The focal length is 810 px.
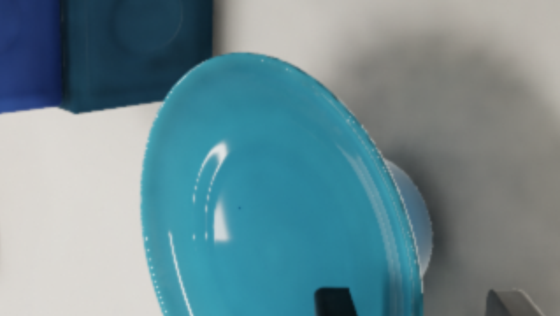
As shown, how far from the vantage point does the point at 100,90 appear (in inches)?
9.70

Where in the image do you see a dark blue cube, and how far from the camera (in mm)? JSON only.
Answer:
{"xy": [134, 14], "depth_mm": 247}

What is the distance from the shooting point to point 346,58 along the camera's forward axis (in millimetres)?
230

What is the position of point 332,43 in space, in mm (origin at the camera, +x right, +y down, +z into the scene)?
(15, -32, 233)

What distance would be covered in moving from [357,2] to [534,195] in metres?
0.070

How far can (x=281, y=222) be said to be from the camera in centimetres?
19.4

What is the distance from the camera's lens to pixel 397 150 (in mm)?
222

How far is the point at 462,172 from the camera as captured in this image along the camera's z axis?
208 millimetres

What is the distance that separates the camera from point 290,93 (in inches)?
7.16

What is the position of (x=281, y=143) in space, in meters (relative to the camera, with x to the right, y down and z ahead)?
(0.000, -0.003, 0.190)

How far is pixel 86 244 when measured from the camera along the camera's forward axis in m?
0.358

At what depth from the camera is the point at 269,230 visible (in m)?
0.198
